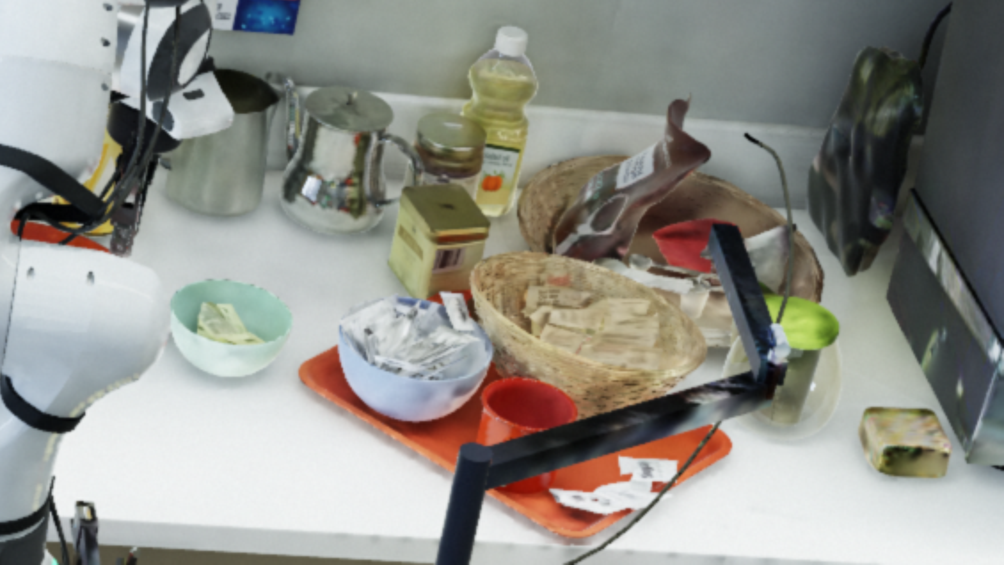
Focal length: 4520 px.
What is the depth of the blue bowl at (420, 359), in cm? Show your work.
Actual size ≈ 14.9 cm
Opposite edges: (341, 359), (491, 353)
Size in pixels = √((491 − 341)² + (359 − 353)²) = 150 px
Depth = focal length × actual size / size in pixels = 4520 × 14.9 / 150 = 449.0 cm
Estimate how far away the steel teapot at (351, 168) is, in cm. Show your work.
Actual size ≈ 15.1 cm
Opposite edges: (349, 234), (354, 87)
Size in pixels = √((354 − 349)² + (234 − 87)²) = 147 px
Depth = focal length × actual size / size in pixels = 4520 × 15.1 / 147 = 464.3 cm
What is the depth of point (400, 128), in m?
4.705
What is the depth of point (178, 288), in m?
4.473
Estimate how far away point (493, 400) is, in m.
4.273
